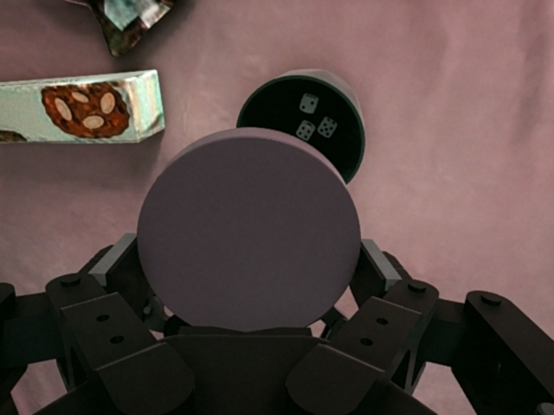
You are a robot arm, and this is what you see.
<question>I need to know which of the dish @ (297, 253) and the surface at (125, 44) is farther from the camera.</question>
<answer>The surface at (125, 44).</answer>
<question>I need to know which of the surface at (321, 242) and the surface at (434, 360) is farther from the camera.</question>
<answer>The surface at (321, 242).</answer>
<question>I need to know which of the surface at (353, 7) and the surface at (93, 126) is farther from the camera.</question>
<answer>The surface at (93, 126).</answer>
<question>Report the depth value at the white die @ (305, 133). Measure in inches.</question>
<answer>Around 10.7 inches.</answer>
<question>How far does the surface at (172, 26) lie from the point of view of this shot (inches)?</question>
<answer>Around 10.7 inches.</answer>
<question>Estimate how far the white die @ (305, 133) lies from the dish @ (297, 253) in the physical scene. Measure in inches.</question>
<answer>Around 6.1 inches.</answer>
